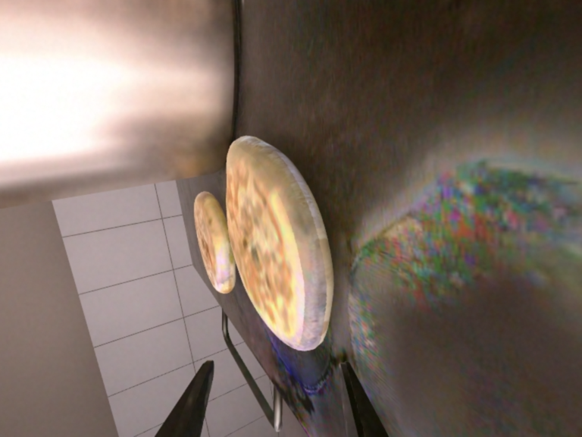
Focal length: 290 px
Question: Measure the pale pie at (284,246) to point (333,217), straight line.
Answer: around 2.7 cm

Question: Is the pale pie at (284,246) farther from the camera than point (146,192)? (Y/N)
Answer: N

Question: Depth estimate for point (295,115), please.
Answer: around 15.3 cm

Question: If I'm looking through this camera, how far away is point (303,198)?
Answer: around 13.5 cm

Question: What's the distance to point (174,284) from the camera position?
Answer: around 166.8 cm

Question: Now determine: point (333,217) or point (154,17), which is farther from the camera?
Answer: point (154,17)

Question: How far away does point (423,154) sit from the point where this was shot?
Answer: around 9.1 cm

